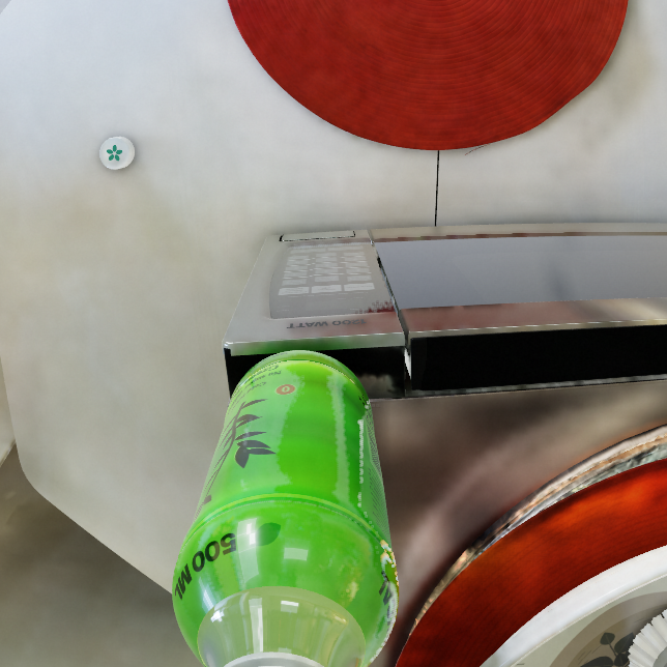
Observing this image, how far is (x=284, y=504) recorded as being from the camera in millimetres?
168

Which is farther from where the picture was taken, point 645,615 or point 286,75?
point 286,75

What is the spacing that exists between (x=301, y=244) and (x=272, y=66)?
0.17m

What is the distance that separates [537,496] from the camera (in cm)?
33.1

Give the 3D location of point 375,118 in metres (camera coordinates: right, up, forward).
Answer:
(0.037, 0.191, 0.552)

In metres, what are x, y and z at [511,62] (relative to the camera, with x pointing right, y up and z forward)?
(0.159, 0.245, 0.534)

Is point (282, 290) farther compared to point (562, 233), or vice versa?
point (562, 233)

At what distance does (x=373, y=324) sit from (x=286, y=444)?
5.02 inches

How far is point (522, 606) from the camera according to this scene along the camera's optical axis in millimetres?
349

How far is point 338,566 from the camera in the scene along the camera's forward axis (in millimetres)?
157

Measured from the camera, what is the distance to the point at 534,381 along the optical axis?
313 mm

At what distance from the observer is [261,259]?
475 mm

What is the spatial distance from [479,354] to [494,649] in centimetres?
19.4

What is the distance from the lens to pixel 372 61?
53.4 centimetres

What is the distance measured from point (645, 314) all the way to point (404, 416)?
0.14 meters

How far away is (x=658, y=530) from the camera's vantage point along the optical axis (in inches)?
13.21

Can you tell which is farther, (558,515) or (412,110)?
(412,110)

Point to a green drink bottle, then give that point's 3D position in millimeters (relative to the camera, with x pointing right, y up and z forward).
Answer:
[268, 512], at (-17, -47, 165)
